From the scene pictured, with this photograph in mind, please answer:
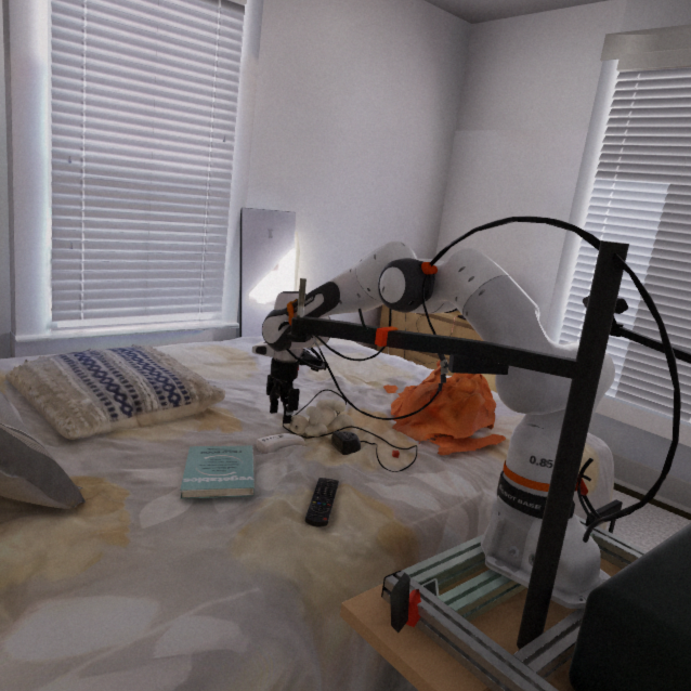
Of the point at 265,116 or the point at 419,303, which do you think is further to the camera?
the point at 265,116

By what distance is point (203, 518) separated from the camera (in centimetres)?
122.6

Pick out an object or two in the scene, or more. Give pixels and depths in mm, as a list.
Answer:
- cream plush toy (322, 420): 1749 mm
- black tv remote (322, 506): 1275 mm
- teal book (227, 470): 1390 mm
- white remote (288, 439): 1620 mm

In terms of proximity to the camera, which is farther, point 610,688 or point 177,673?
point 177,673

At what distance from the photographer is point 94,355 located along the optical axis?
5.949 ft

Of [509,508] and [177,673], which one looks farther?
[509,508]

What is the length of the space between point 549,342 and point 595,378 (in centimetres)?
16.6

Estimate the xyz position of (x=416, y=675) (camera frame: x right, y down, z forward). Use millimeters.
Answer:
(101, 468, 835)

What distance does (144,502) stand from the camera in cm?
126.8

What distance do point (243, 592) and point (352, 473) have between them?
1.713ft

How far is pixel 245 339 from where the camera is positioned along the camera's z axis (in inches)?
103.58

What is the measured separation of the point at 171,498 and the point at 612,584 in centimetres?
89.8

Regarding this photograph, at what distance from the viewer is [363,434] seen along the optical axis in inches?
68.32

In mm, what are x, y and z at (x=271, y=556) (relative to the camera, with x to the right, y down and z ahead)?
(-138, 392, 1095)

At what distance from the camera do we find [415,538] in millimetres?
1288

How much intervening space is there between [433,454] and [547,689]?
35.33 inches

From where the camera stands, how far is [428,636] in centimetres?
90.0

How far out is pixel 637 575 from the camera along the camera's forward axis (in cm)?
82.8
